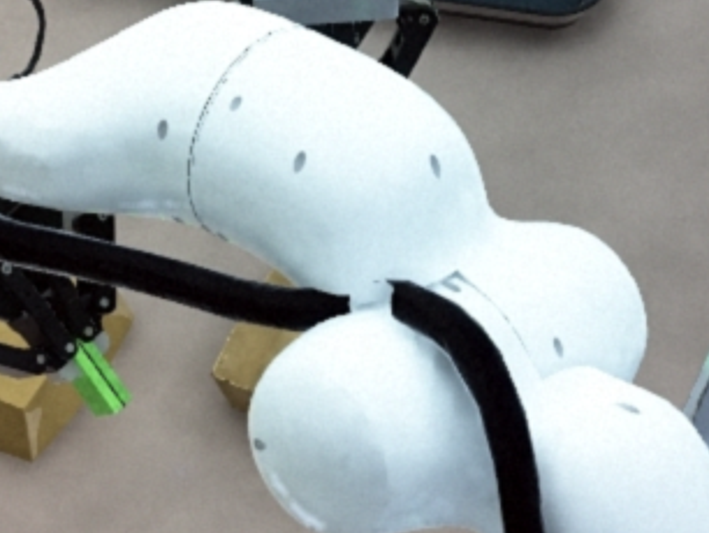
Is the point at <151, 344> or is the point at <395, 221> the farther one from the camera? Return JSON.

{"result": "point at <151, 344>"}

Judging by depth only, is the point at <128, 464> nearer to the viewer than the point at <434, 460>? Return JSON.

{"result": false}

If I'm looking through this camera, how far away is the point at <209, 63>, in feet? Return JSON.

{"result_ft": 7.4}

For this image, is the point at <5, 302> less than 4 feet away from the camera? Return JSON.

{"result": false}

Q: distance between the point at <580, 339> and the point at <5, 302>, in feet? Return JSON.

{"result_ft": 1.3}

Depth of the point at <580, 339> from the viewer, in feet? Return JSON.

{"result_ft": 7.4}

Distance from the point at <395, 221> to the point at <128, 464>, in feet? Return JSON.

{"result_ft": 1.9}

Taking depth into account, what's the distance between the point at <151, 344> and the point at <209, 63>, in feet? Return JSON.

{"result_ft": 1.9}

